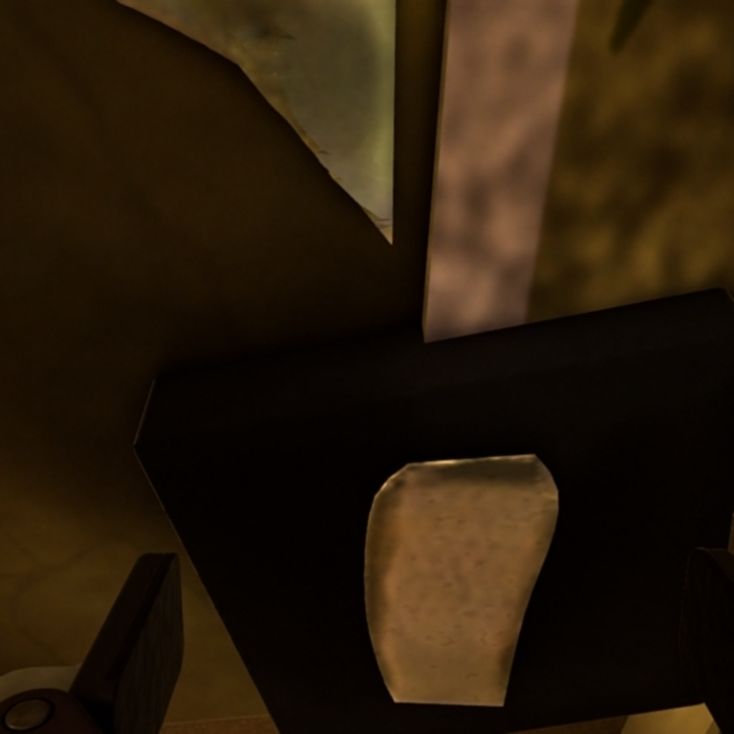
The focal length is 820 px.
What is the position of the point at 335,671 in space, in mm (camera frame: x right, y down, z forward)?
(-10, 99, 267)

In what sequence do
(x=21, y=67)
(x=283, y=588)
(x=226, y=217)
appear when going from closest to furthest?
(x=21, y=67) → (x=226, y=217) → (x=283, y=588)

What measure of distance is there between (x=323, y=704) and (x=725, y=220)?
0.649ft

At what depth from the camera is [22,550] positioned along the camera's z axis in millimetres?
272

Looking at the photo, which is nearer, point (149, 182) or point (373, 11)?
point (373, 11)

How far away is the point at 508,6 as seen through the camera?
16.3cm

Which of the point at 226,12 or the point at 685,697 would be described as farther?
the point at 685,697

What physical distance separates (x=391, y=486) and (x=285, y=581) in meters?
0.053

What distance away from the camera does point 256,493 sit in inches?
8.57

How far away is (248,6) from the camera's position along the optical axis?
0.485ft

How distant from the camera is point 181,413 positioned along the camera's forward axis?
0.693 ft

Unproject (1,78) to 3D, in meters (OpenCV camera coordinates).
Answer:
(-0.080, -0.063, 0.180)

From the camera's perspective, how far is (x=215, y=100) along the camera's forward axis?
0.184 m

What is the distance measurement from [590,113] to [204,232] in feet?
0.309

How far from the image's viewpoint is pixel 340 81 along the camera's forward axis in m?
0.169

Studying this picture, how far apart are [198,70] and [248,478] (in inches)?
3.93

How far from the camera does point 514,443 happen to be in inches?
8.21
